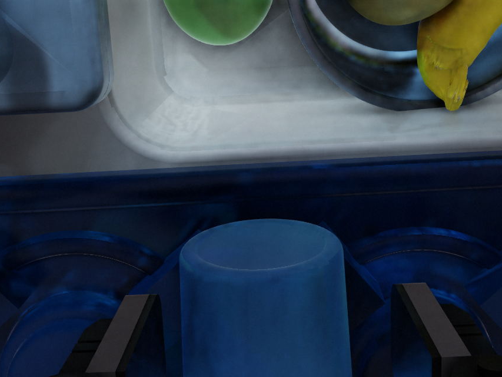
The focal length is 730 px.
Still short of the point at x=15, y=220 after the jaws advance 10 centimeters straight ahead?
no
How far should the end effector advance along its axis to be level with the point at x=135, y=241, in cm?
5.4 centimeters
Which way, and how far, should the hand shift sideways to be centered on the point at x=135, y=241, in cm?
3.9 centimeters to the left
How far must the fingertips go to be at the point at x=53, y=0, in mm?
99 millimeters
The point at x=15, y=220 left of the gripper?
yes
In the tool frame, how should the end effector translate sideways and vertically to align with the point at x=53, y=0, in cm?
5.4 centimeters to the left, then 7.0 centimeters up
